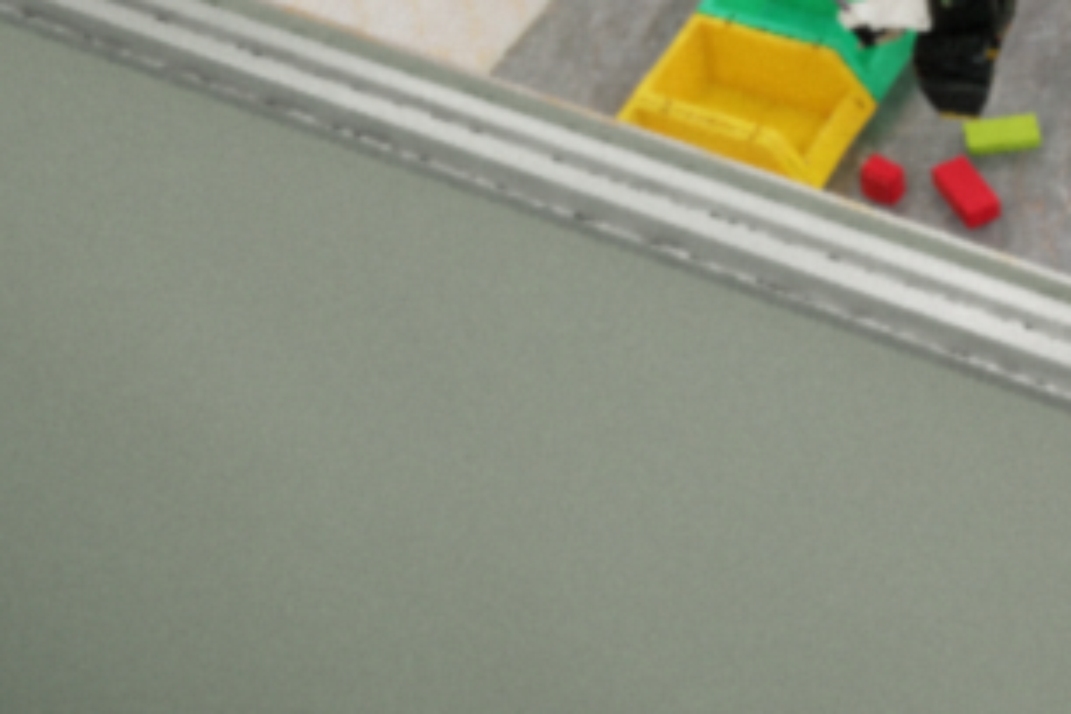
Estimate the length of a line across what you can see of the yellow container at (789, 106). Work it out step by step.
Physical size ≈ 18.6 cm
Edges: (672, 42), (856, 136)
Apparent size = sqrt((856 - 672)^2 + (136 - 42)^2) = 207 px
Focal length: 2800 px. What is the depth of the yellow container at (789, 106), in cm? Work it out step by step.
Distance from the camera = focal length * physical size / apparent size = 2800 * 18.6 / 207 = 251.6 cm
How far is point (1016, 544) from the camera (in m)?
1.25
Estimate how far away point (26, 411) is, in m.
1.74
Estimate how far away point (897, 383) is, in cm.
122.2
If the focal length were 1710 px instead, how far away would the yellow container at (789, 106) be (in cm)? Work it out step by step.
Distance from the camera = focal length * physical size / apparent size = 1710 * 18.6 / 207 = 153.7 cm
